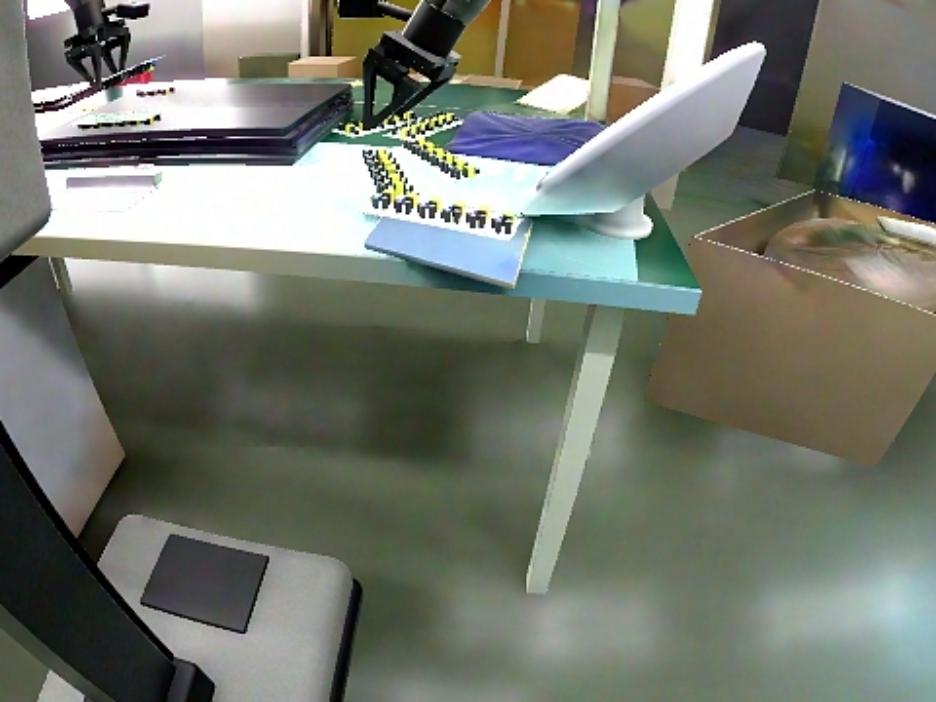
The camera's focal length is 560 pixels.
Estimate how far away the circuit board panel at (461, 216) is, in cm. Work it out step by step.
Physical size ≈ 17.5 cm
Endpoints: (370, 198), (518, 228)
Size in pixels = √((518 - 370)² + (228 - 198)²) = 151 px
Depth = focal length · physical size / size in pixels = 560 · 17.5 / 151 = 64.9 cm
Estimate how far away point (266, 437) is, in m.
1.277
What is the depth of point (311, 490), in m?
1.171
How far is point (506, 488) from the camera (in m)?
1.256
